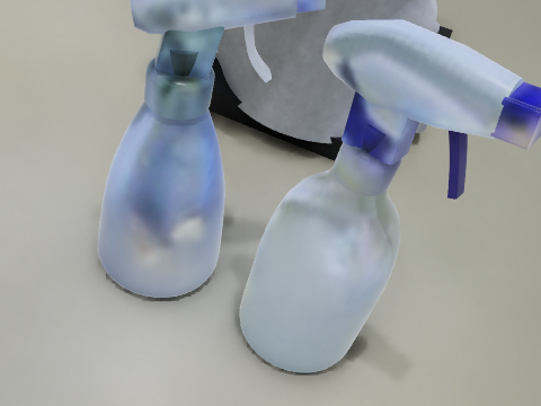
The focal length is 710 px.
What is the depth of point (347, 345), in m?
0.387
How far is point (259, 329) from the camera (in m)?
0.386
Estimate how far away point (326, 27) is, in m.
0.457
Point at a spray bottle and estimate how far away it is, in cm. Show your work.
Position in the image: (318, 244)
Edge pixels: (258, 247), (379, 296)
Apparent size = sqrt((379 - 258)^2 + (296 - 247)^2) = 131 px
Physical size: about 6.5 cm
Depth = focal length * physical size / apparent size = 710 * 6.5 / 131 = 35.2 cm
